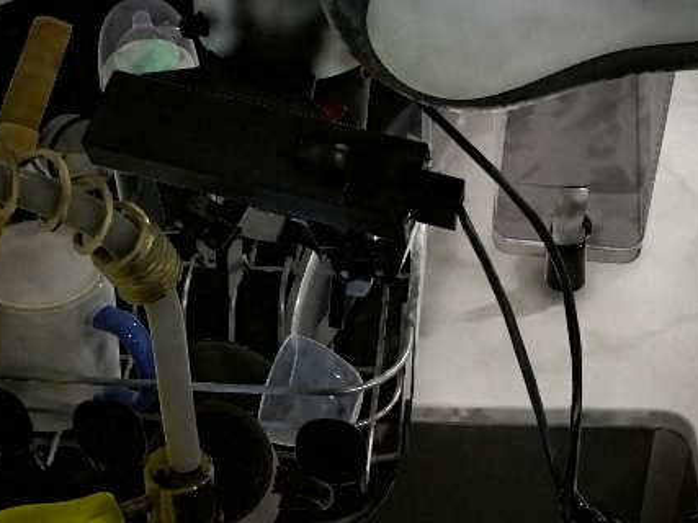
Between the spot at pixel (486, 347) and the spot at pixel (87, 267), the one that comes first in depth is the spot at pixel (87, 267).
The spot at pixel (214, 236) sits 29.5 in from the camera.
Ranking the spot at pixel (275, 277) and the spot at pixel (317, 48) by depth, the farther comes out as the spot at pixel (275, 277).
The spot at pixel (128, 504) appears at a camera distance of 24.7 in.
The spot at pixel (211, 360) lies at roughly 34.0 in from the camera.
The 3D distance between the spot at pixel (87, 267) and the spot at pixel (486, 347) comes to 11.8 in.
